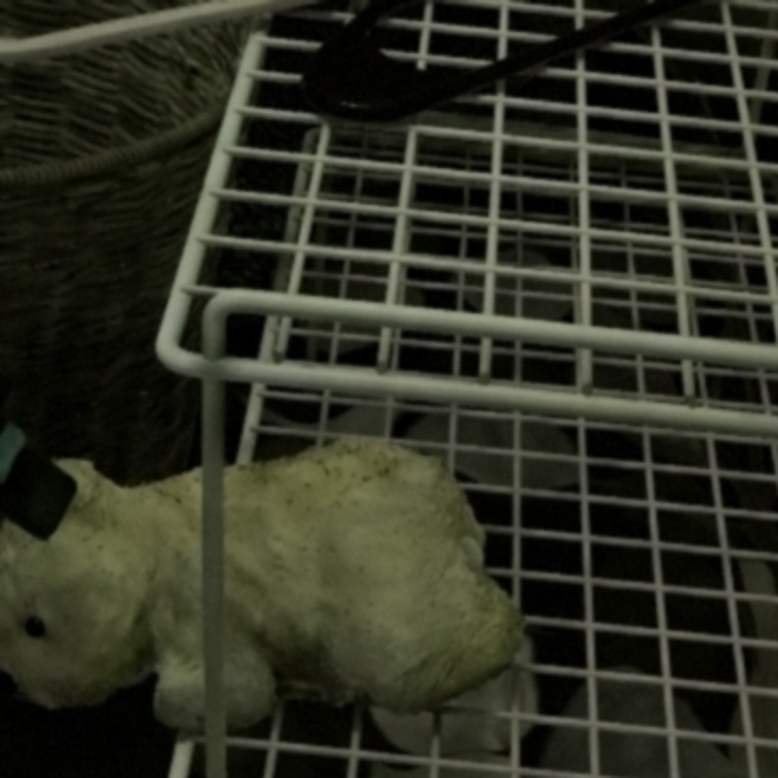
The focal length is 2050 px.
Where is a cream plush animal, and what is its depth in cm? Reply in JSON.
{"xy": [367, 570], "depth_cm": 67.1}
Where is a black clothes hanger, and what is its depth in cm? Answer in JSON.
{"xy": [346, 56], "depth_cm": 67.1}
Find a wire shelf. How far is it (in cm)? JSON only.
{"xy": [214, 482], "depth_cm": 55.3}
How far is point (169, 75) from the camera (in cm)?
97.4
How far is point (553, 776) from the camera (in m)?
0.682
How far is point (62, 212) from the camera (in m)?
0.794
